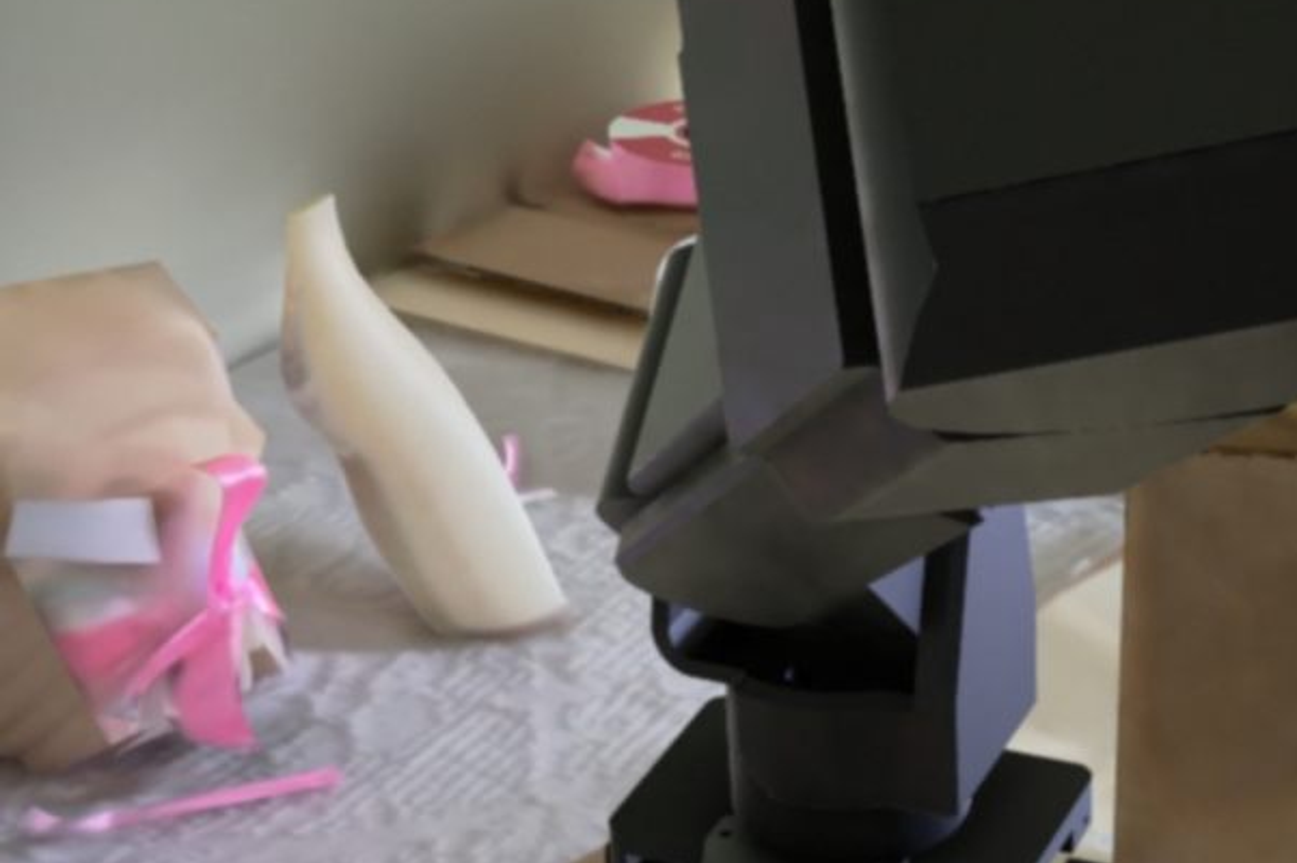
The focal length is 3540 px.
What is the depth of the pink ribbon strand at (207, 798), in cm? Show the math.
True size ≈ 9.5 cm
Opposite edges: (17, 826), (338, 780)
Size in the image = √((338 − 17)² + (826 − 780)²) = 324 px
Depth = focal length × true size / size in the image = 3540 × 9.5 / 324 = 103.8 cm
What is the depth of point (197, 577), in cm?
106.7
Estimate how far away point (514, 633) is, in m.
1.159
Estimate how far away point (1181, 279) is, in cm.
47.1
